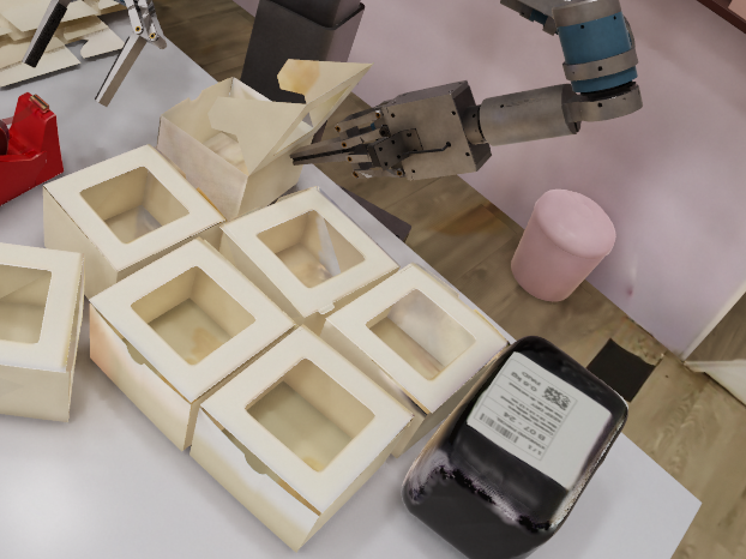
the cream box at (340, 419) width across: 0.142 metres
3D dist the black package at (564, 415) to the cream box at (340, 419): 0.196 metres
